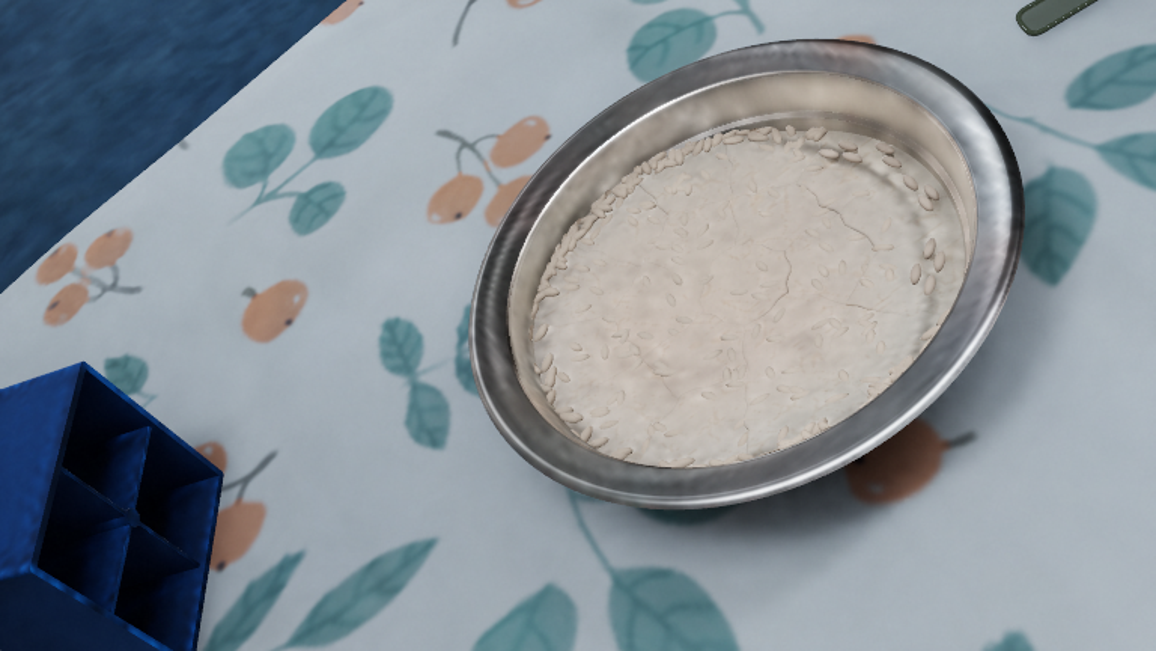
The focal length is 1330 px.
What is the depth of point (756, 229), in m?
0.333
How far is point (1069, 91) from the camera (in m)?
0.348
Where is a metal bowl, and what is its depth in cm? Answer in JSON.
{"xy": [863, 92], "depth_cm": 33.1}
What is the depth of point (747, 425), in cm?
29.4
